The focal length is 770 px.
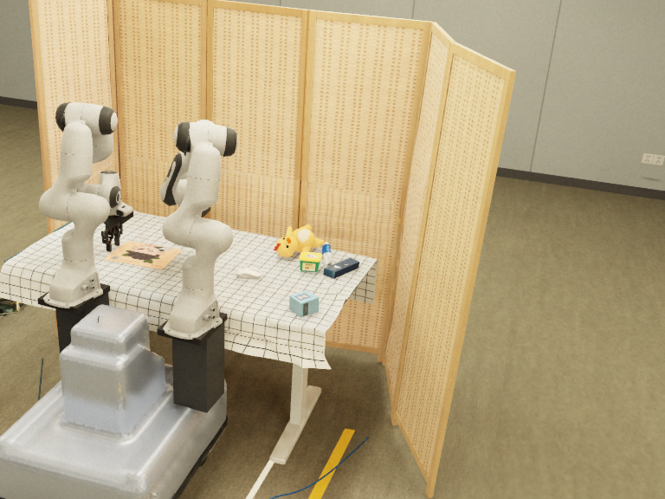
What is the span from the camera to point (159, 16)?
355.8 cm

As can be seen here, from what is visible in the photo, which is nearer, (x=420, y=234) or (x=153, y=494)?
(x=153, y=494)

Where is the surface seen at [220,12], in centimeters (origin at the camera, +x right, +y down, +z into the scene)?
(-50.7, -107.0, 345.8)

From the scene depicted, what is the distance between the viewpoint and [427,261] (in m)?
3.06

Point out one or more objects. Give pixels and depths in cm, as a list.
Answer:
- dark blue box (331, 273): 316.0 cm
- orange mousepad (125, 253): 324.5 cm
- light blue box (299, 302): 283.4 cm
- yellow plush toy (298, 243): 331.4 cm

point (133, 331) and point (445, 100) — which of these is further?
point (445, 100)

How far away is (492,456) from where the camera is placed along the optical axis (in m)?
3.34

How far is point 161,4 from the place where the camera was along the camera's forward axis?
3535 mm

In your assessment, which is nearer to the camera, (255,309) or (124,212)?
(255,309)

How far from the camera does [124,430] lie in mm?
2682

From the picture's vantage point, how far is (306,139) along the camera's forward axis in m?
3.56

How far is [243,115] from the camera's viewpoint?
11.848 feet

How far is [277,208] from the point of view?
12.273 feet

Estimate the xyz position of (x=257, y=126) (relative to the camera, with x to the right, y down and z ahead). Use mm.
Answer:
(-354, -578, 3612)

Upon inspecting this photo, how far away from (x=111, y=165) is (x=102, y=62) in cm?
51.3

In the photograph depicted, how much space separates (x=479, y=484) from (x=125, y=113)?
2.41 m

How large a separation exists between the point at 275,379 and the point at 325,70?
1.50 m

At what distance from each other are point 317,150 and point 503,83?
4.324 feet
